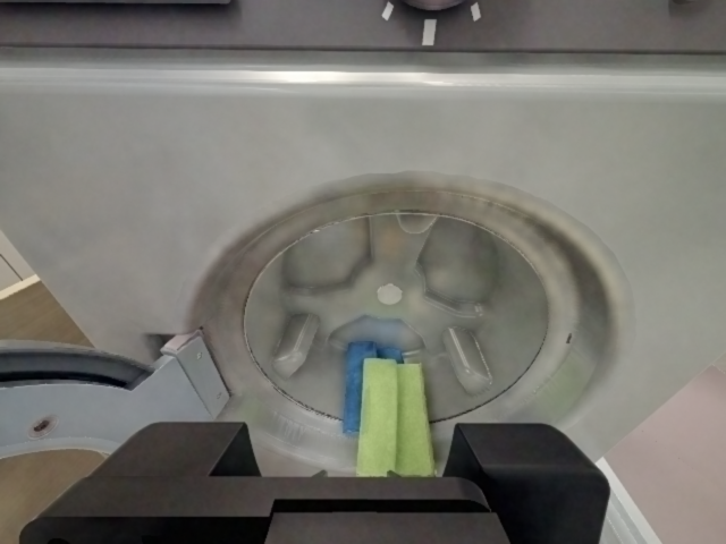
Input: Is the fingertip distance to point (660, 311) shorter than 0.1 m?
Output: no
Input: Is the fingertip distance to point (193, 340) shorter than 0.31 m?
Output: yes
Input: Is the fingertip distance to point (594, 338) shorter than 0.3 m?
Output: yes
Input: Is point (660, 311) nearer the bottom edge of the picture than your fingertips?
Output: no
